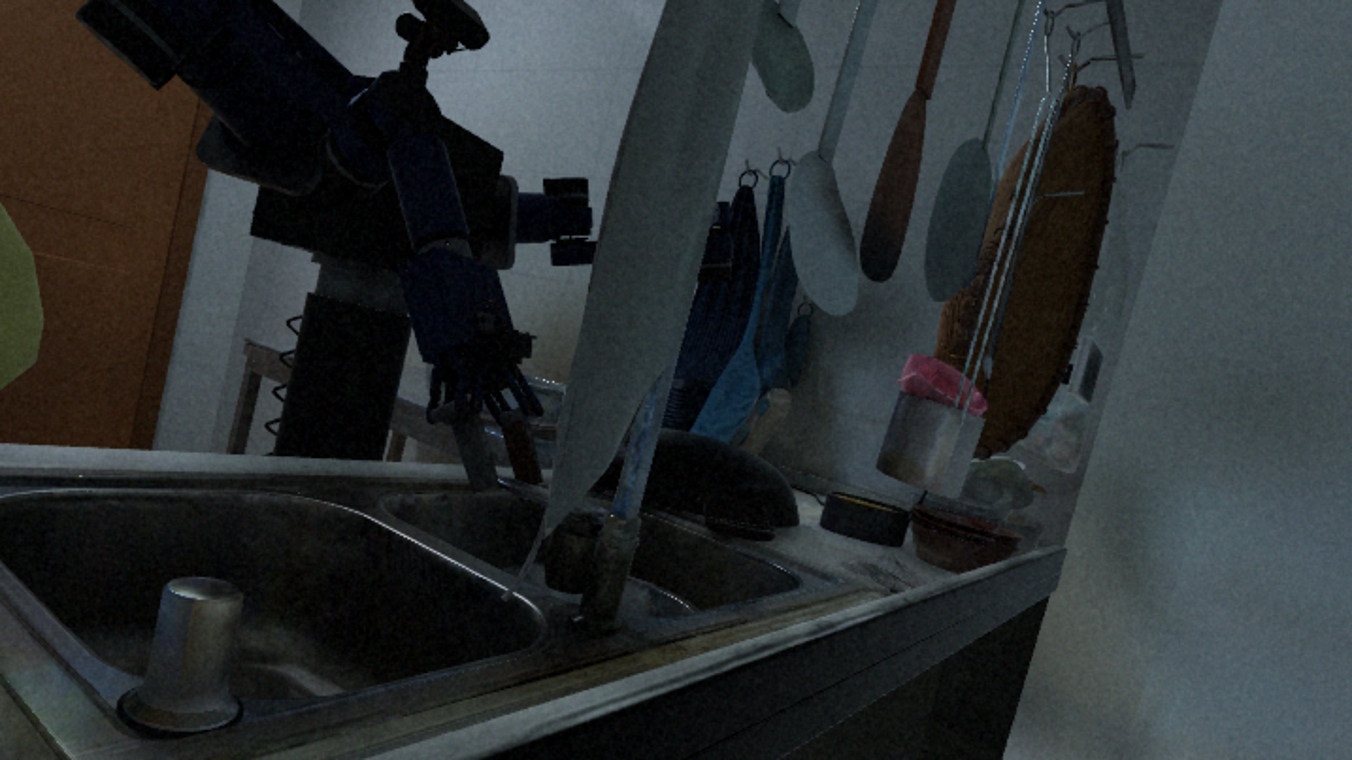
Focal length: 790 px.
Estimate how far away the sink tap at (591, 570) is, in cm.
58.8
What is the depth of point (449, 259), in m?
0.621
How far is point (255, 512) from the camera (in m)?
0.704
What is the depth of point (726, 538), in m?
1.003
